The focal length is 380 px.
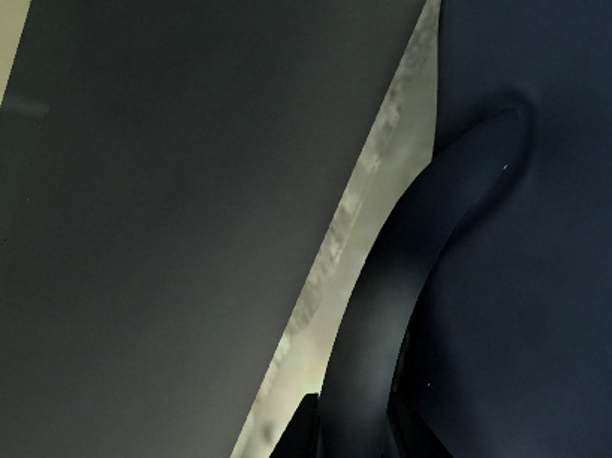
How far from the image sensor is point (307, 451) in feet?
0.22

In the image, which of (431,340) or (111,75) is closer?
(111,75)

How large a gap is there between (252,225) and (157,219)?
46 mm

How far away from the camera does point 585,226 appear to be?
0.08 metres

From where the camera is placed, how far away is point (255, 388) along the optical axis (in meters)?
0.23

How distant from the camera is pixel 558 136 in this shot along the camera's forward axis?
0.08 m

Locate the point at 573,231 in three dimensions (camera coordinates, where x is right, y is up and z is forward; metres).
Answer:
(0.061, 0.000, 0.082)

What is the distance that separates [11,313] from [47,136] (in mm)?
35

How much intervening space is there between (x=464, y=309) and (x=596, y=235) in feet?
0.11

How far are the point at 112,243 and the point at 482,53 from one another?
9.8cm

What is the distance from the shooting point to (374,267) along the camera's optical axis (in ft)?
0.27

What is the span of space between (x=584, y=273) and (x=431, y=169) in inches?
1.63

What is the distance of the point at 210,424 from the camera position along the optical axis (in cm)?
19.5

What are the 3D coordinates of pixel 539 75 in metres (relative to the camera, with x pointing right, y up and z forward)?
(0.055, 0.036, 0.084)

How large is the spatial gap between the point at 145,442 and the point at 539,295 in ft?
0.46

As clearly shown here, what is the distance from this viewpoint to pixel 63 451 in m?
0.11

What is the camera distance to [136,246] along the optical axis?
0.320 feet

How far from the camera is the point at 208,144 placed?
0.10 m

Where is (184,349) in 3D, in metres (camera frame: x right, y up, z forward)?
(-0.041, -0.042, 0.141)
